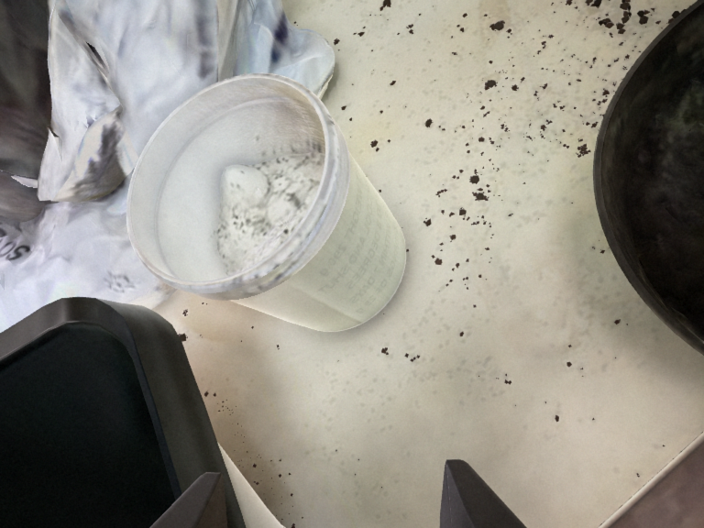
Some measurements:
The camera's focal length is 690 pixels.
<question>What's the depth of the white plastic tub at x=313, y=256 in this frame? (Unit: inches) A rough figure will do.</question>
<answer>10 in.</answer>
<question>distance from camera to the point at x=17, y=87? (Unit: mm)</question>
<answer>292 mm.</answer>
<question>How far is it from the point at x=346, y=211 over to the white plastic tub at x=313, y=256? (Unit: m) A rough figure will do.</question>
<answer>0.02 m.</answer>
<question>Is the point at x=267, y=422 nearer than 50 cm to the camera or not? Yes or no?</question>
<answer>Yes.</answer>
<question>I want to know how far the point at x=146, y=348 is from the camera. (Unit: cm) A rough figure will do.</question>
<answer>19 cm.</answer>
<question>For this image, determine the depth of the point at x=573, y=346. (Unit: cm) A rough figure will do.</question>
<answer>30 cm.</answer>
